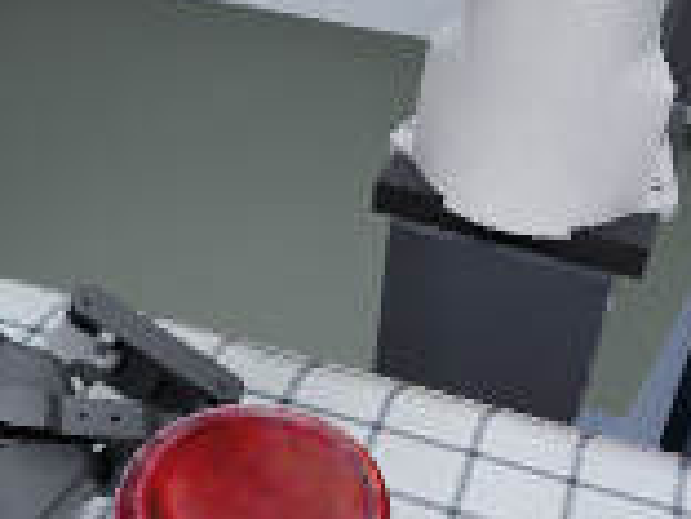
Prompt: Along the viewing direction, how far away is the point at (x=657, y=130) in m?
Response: 0.602 meters

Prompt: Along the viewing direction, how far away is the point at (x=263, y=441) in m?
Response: 0.235 meters

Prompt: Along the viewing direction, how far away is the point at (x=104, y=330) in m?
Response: 0.297 meters

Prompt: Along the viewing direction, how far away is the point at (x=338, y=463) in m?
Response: 0.231 meters

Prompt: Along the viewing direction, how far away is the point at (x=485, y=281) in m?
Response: 0.635 meters

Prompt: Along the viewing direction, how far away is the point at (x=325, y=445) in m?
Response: 0.235 meters

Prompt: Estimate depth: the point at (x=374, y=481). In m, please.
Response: 0.227 meters

